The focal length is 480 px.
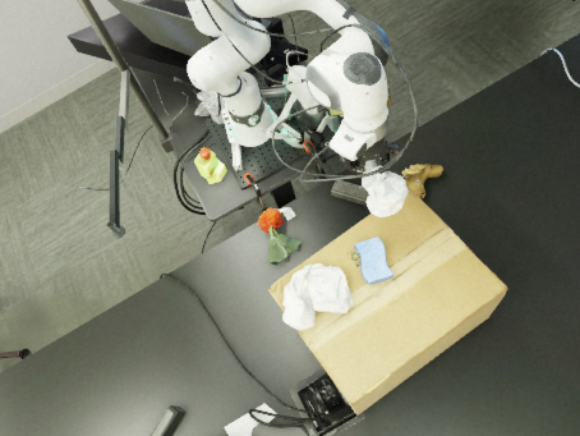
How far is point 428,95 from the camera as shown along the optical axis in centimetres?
262.0

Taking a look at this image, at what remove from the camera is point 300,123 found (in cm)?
160.1

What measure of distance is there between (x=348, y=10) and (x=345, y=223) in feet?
2.451

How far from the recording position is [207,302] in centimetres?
153.1

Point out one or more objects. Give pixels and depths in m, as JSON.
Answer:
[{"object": "cardboard box", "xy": [442, 267], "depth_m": 1.181}, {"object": "crumpled white bag", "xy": [386, 191], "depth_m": 1.070}, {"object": "white towel", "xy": [331, 280], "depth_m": 1.178}]

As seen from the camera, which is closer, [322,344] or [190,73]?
[322,344]

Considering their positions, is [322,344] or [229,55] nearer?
[322,344]

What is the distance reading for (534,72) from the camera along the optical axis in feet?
5.580

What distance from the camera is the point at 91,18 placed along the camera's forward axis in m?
1.277

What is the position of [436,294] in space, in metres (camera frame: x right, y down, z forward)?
(0.349, 0.185, 1.157)

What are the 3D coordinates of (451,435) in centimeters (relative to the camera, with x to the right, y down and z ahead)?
(42.2, 57.1, 125.4)

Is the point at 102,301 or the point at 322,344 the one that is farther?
the point at 102,301

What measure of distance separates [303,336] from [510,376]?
58.9 centimetres

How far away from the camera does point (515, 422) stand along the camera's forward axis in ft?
4.081

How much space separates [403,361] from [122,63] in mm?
1149

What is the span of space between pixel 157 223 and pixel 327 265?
1.569 meters

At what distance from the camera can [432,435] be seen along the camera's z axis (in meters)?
1.261

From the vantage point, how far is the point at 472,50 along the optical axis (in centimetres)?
269.8
